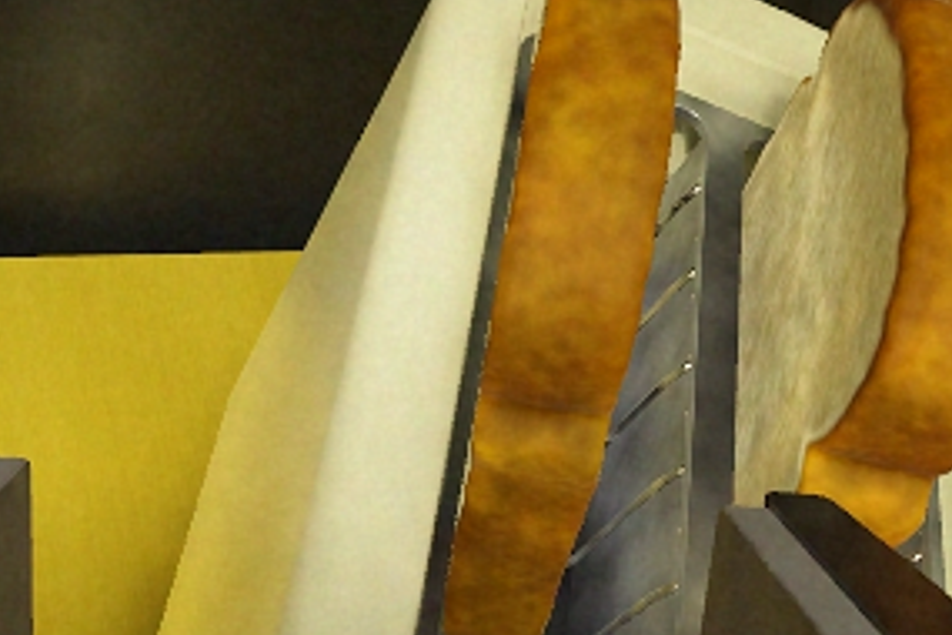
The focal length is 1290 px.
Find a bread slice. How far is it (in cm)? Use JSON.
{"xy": [566, 168], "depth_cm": 14.6}
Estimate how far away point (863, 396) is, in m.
0.16
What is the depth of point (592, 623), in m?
0.22
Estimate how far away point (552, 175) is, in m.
0.15
